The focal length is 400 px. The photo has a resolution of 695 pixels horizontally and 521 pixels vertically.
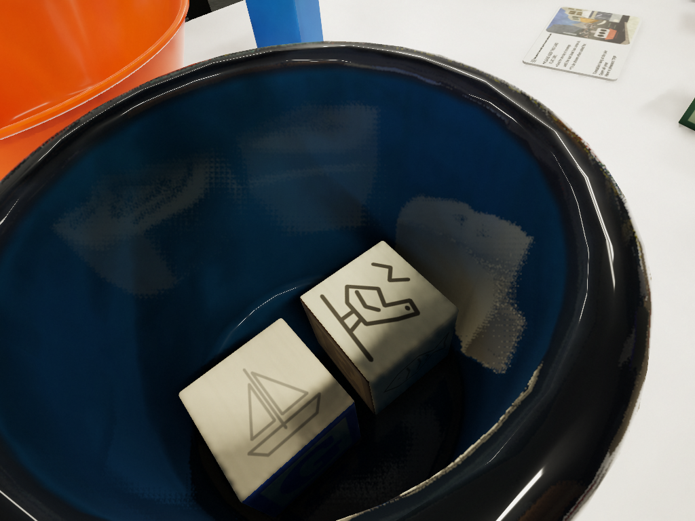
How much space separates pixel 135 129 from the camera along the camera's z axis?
8.1 cm

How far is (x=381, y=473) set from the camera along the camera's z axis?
108mm

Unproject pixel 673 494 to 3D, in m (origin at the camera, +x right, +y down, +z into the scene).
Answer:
(0.091, 0.066, 0.112)

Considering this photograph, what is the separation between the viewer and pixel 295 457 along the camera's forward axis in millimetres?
84

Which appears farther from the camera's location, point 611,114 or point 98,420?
point 611,114

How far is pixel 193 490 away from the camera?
0.302 ft

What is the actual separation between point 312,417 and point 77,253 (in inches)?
2.29

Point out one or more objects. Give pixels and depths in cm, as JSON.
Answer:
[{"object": "small picture card", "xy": [607, 47], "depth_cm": 24.8}]

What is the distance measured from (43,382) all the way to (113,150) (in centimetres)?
4.4

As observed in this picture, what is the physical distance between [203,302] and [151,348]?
0.022m

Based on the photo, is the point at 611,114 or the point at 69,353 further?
the point at 611,114

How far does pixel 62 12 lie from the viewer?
0.773 feet

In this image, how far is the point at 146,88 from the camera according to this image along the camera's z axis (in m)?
0.081

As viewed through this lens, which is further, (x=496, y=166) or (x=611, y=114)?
(x=611, y=114)

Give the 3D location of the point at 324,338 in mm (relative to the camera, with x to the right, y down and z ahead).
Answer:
(-6, 22, 112)

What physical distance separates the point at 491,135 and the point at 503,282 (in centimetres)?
2.9

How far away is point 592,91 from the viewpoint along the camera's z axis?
22.6cm

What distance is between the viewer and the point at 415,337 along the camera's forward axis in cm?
9.8
